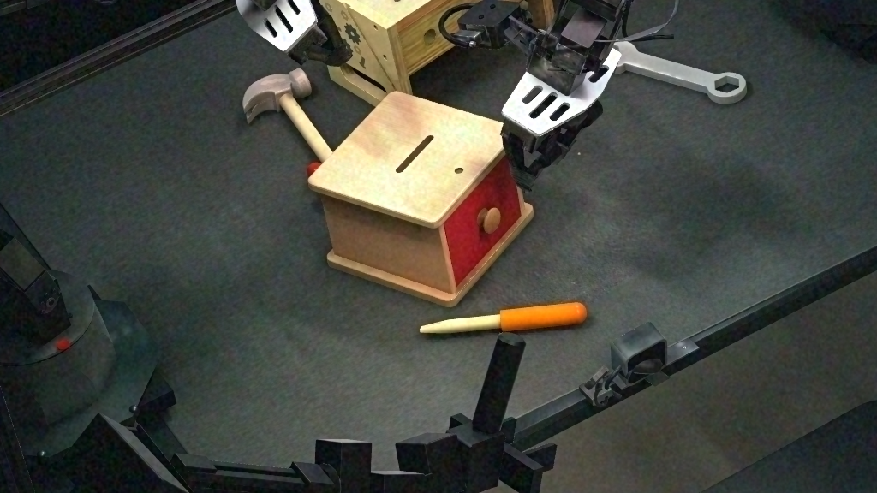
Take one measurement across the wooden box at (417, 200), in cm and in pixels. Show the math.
True size: about 19.7 cm
Edge pixels: (352, 275), (490, 119)
Size in the image = sqrt((490 - 352)^2 + (275 - 119)^2) = 208 px
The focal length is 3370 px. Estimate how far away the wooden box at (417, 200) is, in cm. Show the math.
Distance = focal length * true size / size in the image = 3370 * 19.7 / 208 = 319.2 cm
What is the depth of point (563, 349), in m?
3.069
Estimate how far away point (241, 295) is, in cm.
319.3
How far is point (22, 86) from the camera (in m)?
3.464
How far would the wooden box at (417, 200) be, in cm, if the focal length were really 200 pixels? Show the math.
Distance = focal length * true size / size in the image = 200 * 19.7 / 208 = 18.9 cm
